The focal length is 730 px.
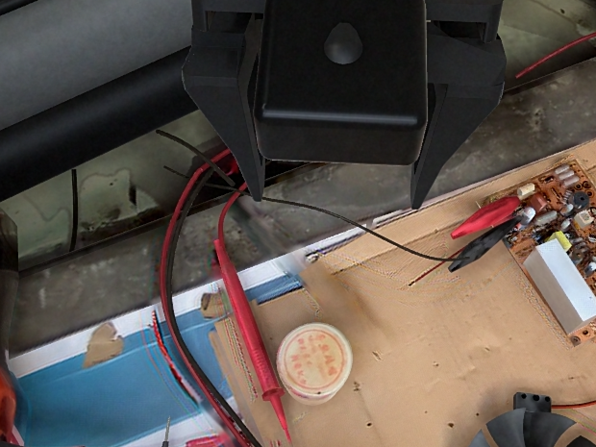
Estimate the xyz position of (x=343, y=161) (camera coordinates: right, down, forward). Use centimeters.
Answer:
(1.2, -1.6, 18.8)

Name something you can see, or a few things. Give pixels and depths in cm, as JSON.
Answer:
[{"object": "small round jar", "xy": [318, 373], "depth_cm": 42.0}, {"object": "small brown circuit board", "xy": [556, 247], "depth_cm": 45.3}, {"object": "dark grey fan", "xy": [522, 426], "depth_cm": 42.3}]

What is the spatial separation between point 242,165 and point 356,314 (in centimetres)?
20.8

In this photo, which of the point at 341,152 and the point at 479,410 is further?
the point at 479,410

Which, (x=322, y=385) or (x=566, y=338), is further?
(x=566, y=338)

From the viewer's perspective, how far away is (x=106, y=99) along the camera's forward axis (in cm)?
58.7

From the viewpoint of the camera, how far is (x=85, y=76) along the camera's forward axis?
1.791 feet

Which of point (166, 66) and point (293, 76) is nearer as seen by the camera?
point (293, 76)

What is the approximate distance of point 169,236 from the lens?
50.1cm

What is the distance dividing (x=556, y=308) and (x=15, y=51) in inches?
15.80

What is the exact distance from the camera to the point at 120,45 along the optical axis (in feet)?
1.77

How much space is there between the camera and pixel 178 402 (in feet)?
1.51

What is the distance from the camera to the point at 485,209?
48.3 centimetres

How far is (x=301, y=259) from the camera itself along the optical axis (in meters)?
0.50

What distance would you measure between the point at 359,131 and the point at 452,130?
10.0 centimetres

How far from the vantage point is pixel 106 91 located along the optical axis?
0.59m

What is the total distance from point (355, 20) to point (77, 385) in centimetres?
35.7

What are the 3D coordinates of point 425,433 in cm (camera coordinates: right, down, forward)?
(7.7, 12.7, 44.3)
